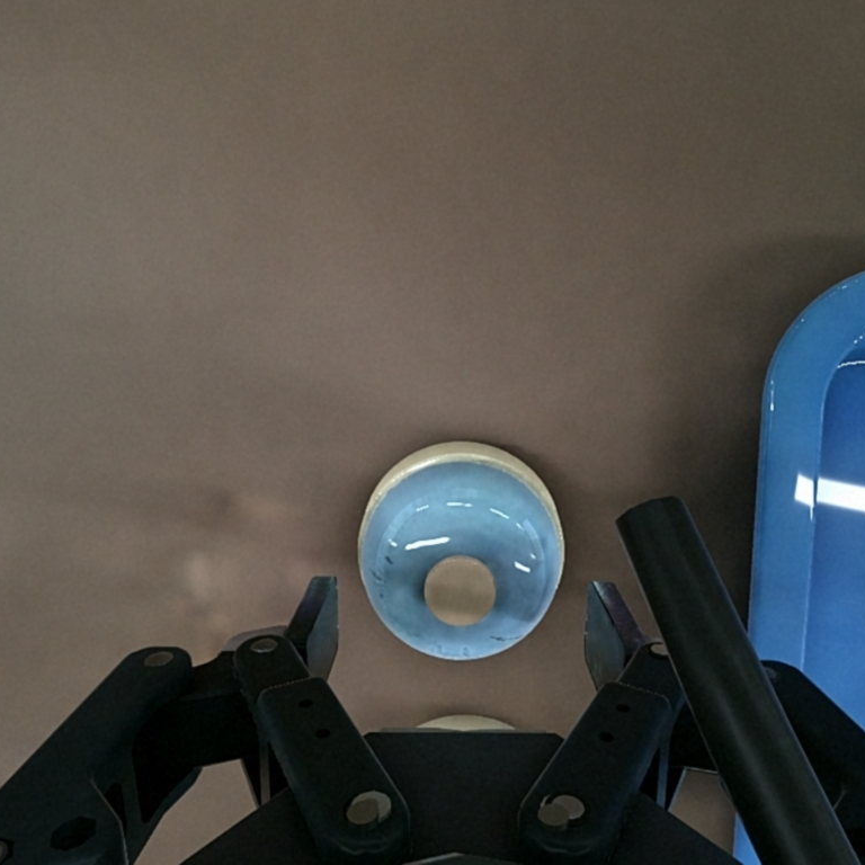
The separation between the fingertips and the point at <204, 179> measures 148 mm.
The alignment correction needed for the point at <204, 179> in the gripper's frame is 78 mm to the left and 118 mm up.
